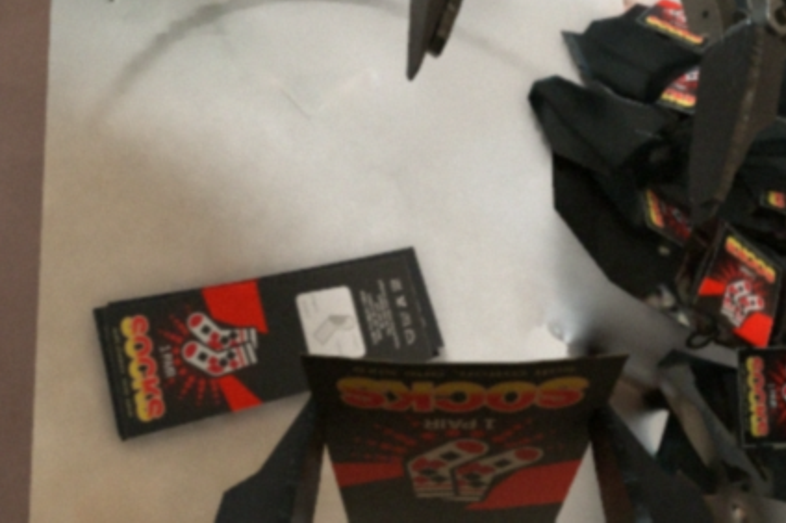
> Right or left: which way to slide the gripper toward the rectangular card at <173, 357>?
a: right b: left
b
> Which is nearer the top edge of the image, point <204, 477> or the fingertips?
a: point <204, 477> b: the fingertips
b
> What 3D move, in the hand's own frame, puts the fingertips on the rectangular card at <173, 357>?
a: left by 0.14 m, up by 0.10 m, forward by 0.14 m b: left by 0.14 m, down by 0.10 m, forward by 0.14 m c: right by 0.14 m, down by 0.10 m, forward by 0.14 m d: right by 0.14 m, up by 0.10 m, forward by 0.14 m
b
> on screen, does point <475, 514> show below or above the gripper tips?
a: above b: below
b
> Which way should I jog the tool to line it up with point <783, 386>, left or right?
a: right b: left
a
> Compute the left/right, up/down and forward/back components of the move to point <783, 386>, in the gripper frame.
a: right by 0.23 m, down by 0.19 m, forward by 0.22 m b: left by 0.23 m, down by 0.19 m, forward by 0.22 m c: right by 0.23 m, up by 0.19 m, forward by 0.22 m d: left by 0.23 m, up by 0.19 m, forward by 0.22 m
a
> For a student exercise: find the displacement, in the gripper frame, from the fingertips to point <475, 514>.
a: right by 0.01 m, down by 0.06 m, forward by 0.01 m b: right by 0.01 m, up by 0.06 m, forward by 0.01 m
a
